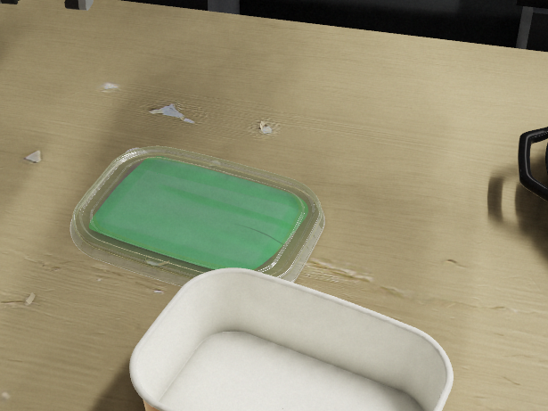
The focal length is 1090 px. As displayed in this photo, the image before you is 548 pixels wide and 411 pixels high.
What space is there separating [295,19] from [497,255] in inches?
21.12

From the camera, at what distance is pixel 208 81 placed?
0.899 meters

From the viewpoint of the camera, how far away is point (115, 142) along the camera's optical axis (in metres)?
0.835

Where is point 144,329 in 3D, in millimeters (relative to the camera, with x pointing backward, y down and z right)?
(-689, 78, -82)

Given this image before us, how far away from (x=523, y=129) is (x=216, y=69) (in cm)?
25.5

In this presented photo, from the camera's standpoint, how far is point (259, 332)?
2.210 feet

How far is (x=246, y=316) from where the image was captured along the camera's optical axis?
671 mm

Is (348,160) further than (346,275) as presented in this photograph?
Yes

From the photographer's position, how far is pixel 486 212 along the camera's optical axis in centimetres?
77.9

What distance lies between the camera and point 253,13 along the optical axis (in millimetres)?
1214

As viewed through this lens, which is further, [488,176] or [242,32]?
[242,32]

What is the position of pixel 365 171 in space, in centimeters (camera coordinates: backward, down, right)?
(-81.2, -2.5, 6.8)

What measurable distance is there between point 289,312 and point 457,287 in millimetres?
131

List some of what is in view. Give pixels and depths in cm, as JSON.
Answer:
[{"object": "clear lid", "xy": [135, 199], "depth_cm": 76.8}]

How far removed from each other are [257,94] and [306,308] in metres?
0.285

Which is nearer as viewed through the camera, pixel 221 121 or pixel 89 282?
pixel 89 282

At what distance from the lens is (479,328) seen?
69.4 cm

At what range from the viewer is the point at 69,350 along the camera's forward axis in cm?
67.5
